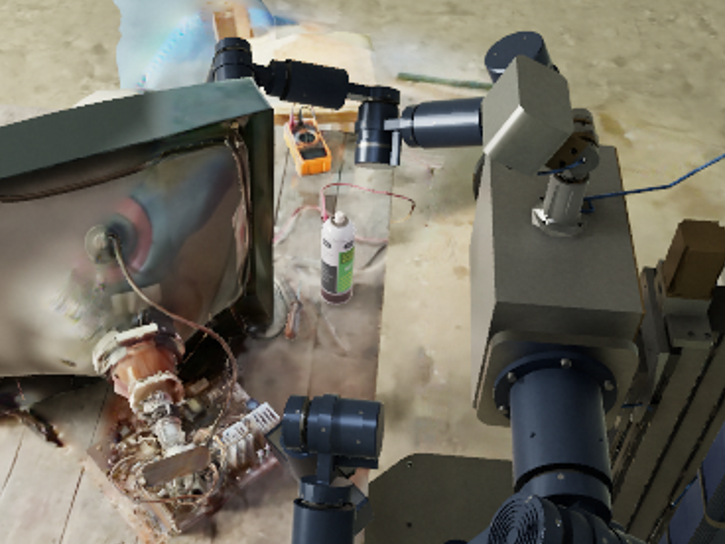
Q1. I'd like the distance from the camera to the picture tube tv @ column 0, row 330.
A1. Close to 1.30 meters.

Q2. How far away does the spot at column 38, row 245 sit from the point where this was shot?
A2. 1.24 meters or so.

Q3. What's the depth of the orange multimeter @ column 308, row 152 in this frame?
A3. About 1.96 meters.

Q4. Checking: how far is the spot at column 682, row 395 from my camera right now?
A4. Close to 1.34 meters.

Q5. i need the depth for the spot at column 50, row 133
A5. Somewhere near 1.28 meters.

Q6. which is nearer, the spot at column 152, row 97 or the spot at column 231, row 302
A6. Looks like the spot at column 152, row 97.

